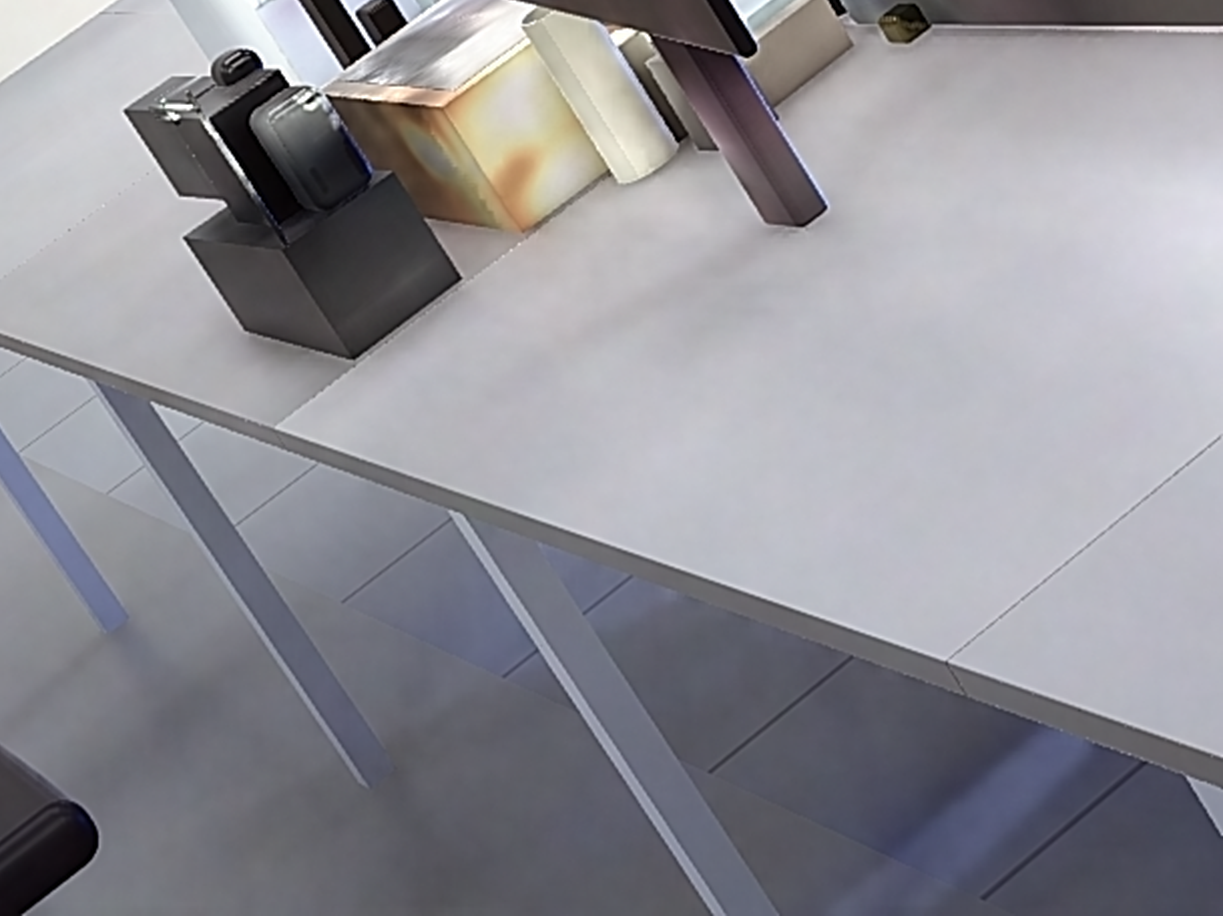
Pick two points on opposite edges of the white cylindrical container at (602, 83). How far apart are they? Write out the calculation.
Physical size ≈ 6.0 cm
Edges: (570, 104), (630, 66)
Size in pixels = √((630 − 570)² + (104 − 66)²) = 71 px
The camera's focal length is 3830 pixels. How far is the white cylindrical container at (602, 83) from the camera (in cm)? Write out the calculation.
Distance = focal length × physical size / size in pixels = 3830 × 6.0 / 71 = 323.7 cm
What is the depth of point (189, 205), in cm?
412.5
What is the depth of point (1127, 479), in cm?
215.0
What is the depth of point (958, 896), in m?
3.48
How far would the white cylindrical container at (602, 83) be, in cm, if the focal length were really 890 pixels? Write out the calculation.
Distance = focal length × physical size / size in pixels = 890 × 6.0 / 71 = 75.2 cm
